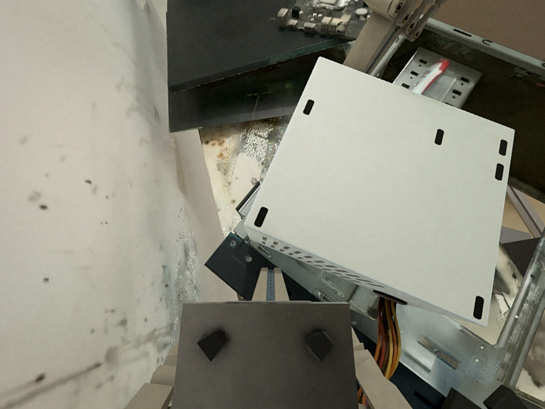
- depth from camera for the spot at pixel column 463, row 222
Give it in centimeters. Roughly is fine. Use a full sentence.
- The depth of the spot at pixel column 463, row 222 is 14 cm.
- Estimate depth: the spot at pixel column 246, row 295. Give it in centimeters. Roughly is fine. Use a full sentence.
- Along the camera's viewing axis, the spot at pixel column 246, row 295 is 20 cm out.
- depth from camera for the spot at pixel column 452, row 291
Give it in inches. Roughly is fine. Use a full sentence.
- From the lens, the spot at pixel column 452, row 291 is about 5 in away.
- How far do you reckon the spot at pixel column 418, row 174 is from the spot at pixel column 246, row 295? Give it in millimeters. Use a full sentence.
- The spot at pixel column 418, row 174 and the spot at pixel column 246, row 295 sit about 162 mm from each other.
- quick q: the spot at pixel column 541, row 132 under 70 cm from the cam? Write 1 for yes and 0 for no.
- 1
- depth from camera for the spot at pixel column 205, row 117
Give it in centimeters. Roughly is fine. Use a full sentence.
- The spot at pixel column 205, row 117 appears at a camera distance of 45 cm.
